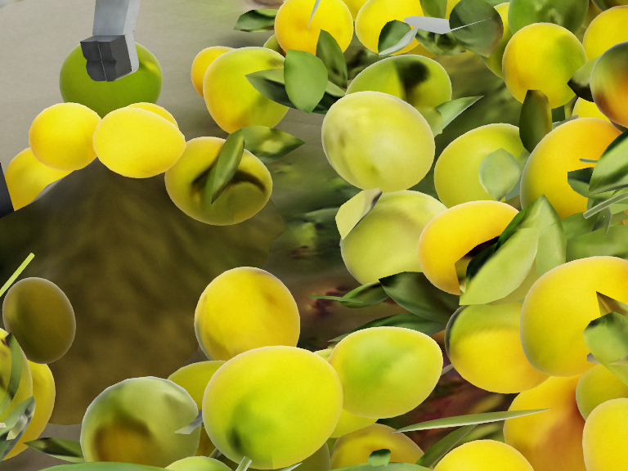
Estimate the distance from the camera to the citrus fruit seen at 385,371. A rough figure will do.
Approx. 21 inches
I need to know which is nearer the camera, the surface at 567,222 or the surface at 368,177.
The surface at 567,222
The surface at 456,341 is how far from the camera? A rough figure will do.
Approx. 22 inches
